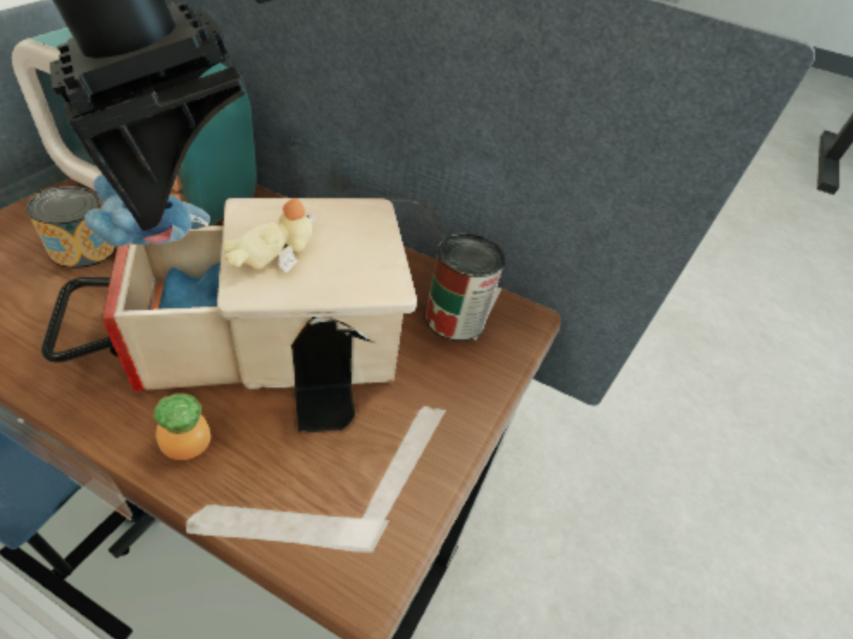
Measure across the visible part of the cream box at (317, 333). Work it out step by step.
Real size ≈ 20.8 cm
Edges: (317, 198), (317, 431)
Apparent size = 431 - 198 = 233 px
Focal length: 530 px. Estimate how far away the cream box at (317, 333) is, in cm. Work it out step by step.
Distance = focal length · real size / apparent size = 530 · 20.8 / 233 = 47.3 cm
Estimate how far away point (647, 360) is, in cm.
150.3
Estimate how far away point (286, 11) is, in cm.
50.8
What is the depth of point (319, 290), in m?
0.403
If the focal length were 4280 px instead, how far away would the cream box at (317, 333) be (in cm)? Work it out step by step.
Distance = focal length · real size / apparent size = 4280 · 20.8 / 233 = 382.1 cm
